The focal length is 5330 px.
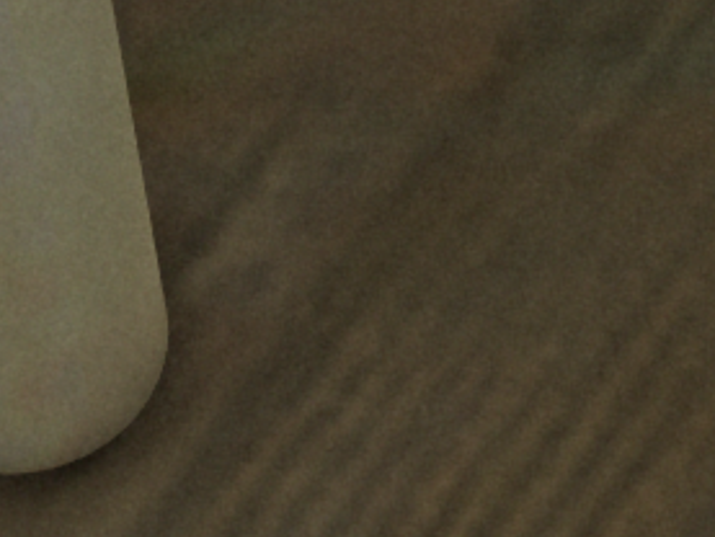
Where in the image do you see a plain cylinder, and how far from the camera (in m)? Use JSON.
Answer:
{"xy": [27, 184], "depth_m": 0.467}

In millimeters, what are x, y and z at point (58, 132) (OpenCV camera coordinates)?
(-26, -12, 464)

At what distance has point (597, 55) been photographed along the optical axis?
532 millimetres

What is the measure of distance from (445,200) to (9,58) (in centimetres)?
8.4

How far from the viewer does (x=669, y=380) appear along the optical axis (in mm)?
513

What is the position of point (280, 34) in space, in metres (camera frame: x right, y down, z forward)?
(-0.008, -0.023, 0.535)

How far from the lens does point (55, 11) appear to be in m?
0.450

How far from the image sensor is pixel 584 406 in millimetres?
512

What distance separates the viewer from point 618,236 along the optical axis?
521 millimetres

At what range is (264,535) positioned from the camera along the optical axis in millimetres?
507

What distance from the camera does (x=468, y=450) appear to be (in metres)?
0.510

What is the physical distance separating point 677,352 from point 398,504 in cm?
3.1

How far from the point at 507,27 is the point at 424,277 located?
30 mm

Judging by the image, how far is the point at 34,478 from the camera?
0.511m
